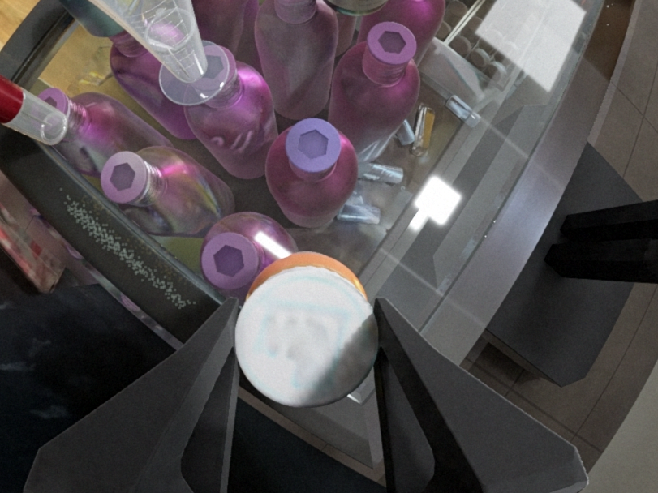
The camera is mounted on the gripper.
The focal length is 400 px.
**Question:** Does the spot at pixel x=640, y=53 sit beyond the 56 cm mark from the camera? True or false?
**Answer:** true

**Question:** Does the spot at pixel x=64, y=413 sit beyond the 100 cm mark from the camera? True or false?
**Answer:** false

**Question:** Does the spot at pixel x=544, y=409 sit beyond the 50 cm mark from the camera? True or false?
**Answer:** true

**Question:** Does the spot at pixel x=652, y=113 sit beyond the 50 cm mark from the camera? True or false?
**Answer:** true

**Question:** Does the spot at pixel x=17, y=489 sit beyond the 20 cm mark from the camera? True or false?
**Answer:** true

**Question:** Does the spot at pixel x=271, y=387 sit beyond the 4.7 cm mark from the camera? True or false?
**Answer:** true

